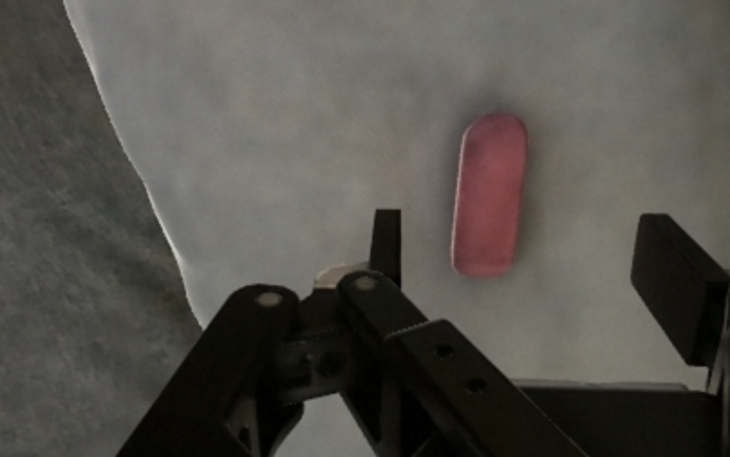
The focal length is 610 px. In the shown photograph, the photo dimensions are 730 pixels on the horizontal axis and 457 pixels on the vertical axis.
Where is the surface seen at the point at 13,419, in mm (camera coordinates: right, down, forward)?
(-294, 157, 535)

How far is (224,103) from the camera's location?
200 mm

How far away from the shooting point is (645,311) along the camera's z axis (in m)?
0.24

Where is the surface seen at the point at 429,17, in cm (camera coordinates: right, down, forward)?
(2.0, -6.7, 18.4)

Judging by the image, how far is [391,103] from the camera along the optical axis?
0.653 feet

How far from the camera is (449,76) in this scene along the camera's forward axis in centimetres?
19.4

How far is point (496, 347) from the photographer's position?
22.9cm

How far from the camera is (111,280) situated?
1.577 feet

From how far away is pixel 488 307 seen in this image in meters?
0.22

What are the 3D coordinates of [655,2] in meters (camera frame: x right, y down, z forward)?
(0.093, -0.073, 0.186)

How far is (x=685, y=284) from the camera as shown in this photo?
13.5 centimetres

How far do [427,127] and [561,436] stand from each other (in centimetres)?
13.8

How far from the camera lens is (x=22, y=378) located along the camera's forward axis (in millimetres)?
521

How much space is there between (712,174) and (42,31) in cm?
36.4
